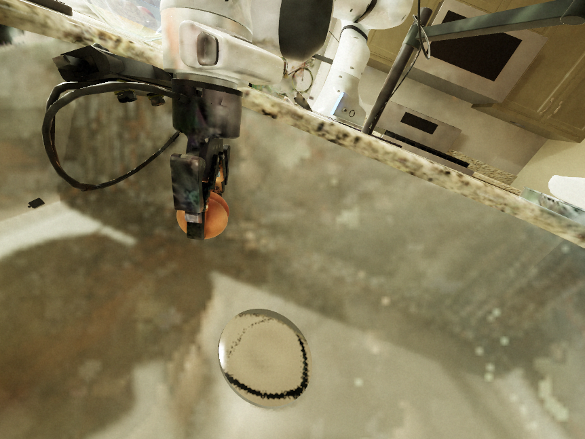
Distance of the orange fruit located at (215, 221) from the lens? Report lengths in cm. Tell me briefly.
Answer:
Roughly 28.8 cm.
Depth reading at the dark ribbed mat located at (42, 0)? Report lengths in cm. Tell me briefly.
Answer:
Somewhere near 25.2 cm.
From this vantage point, how far off is pixel (353, 92)? Report lengths in cm. Answer in a sentence.
Answer:
It's 82.6 cm away.
How distant is pixel (343, 43) from the orange fruit located at (215, 221)? Report lengths in cm. Tell me briefly.
Answer:
About 79.9 cm, straight-line.
